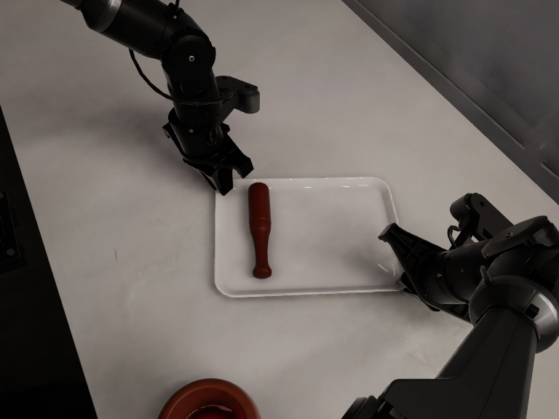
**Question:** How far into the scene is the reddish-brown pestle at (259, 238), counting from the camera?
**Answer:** 608 millimeters

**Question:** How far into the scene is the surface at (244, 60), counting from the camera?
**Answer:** 875 millimeters

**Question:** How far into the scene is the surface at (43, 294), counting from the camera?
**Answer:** 1380 millimeters

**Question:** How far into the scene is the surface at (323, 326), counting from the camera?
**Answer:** 576 millimeters

